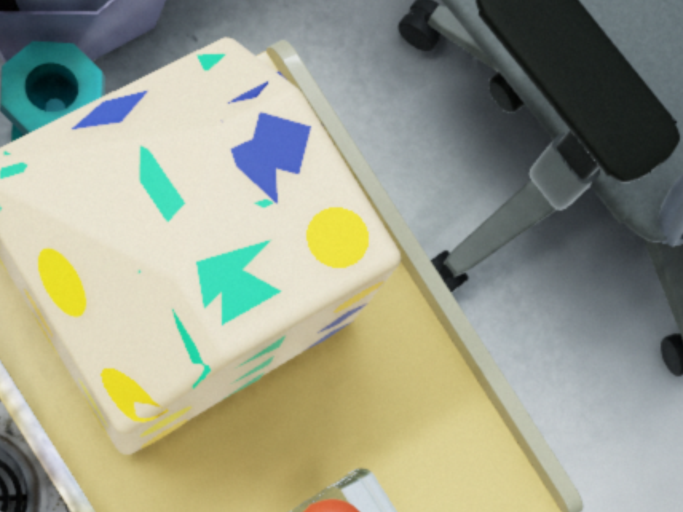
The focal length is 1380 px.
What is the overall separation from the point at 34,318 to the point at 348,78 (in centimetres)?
120.7

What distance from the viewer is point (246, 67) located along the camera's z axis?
2.652 ft

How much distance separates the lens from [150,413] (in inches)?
30.26

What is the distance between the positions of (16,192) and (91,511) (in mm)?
208

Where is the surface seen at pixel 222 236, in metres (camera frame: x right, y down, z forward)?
(-0.063, -0.010, 0.749)

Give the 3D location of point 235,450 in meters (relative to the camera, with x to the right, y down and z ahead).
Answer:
(-0.069, 0.127, 0.902)

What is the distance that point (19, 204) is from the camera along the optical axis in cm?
78.6

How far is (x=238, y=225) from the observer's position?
2.467ft

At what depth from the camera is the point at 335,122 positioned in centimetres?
94.5

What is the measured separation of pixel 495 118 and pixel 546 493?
3.970ft

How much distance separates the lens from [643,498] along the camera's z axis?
197.2 cm

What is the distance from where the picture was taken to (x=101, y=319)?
771 mm

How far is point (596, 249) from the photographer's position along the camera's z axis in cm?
205.0

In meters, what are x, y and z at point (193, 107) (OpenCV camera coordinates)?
(-0.082, -0.082, 0.787)

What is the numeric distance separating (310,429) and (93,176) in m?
0.238

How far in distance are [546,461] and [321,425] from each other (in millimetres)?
152

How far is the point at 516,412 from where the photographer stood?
0.917 metres
